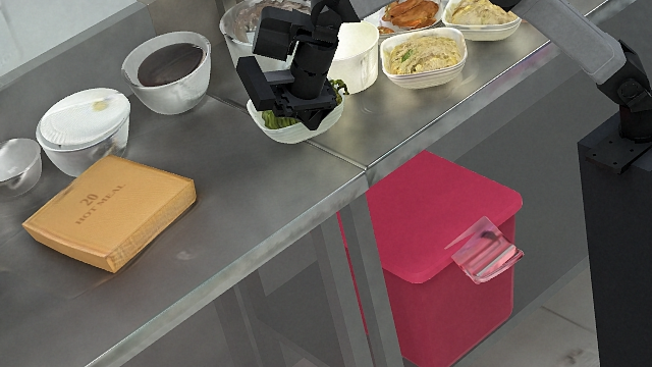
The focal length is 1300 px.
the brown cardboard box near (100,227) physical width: 0.21 metres.
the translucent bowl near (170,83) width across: 0.16 metres.
